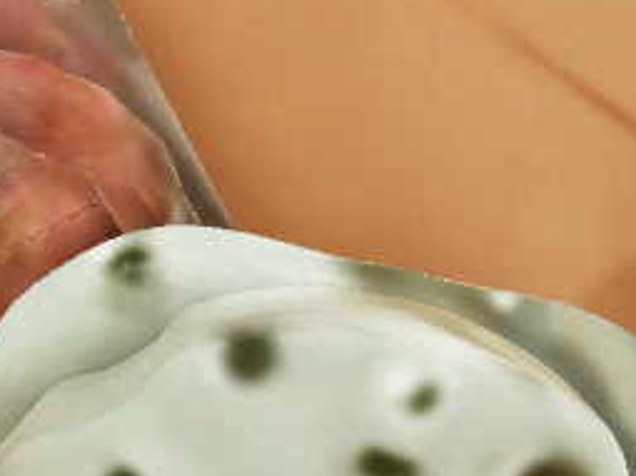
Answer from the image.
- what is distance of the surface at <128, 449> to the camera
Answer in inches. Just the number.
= 3
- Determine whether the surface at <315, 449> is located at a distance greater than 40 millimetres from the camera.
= Yes
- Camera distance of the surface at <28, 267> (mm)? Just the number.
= 122
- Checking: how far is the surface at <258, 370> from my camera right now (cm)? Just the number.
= 9
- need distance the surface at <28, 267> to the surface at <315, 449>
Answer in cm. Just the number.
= 5
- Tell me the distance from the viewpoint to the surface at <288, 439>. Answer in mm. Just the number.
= 86
